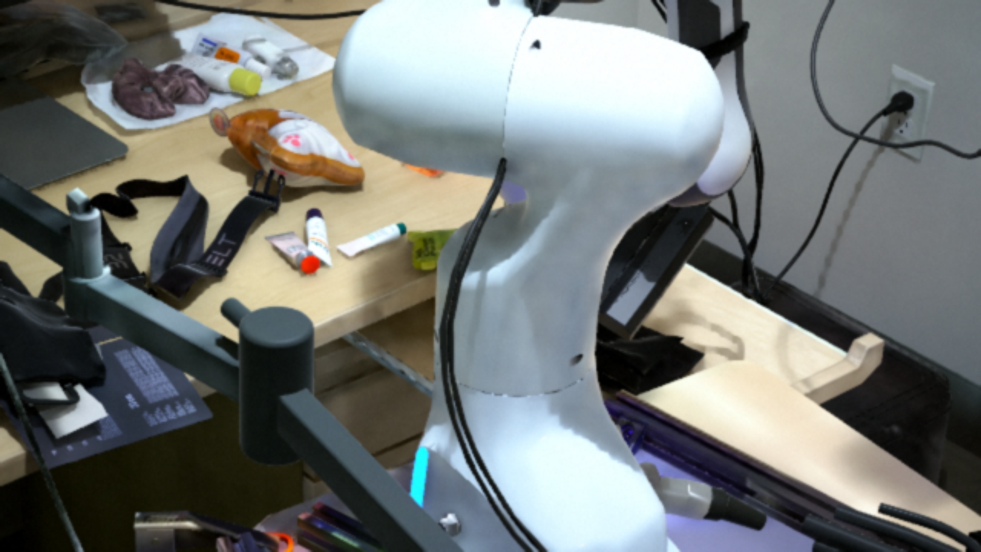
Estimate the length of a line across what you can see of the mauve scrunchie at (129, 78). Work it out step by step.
Actual span ≈ 9.8 cm
Edges: (112, 84), (208, 99)
Span in the image = sqrt((208 - 112)^2 + (99 - 84)^2) = 97 px
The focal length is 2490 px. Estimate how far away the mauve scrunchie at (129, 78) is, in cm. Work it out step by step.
Distance from the camera = focal length * actual span / span in the image = 2490 * 9.8 / 97 = 251.6 cm
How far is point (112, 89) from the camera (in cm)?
252.0
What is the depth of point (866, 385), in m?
3.144
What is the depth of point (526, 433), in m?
1.662
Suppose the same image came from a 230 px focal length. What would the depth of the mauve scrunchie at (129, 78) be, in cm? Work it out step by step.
Distance from the camera = focal length * actual span / span in the image = 230 * 9.8 / 97 = 23.2 cm
